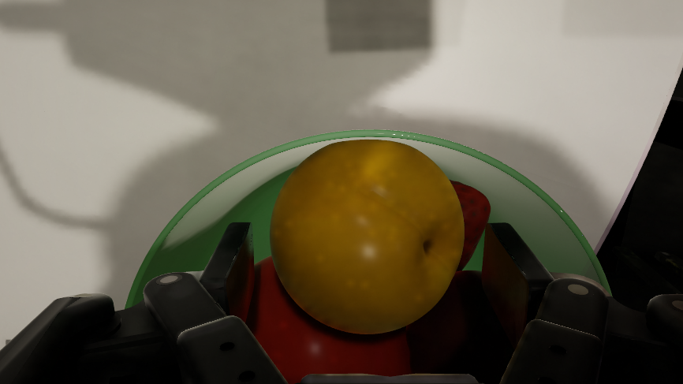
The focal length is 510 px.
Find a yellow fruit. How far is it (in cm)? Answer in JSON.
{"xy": [393, 219], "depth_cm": 13.6}
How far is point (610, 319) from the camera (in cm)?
10.8
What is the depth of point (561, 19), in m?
0.213
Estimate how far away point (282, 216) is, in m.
0.146
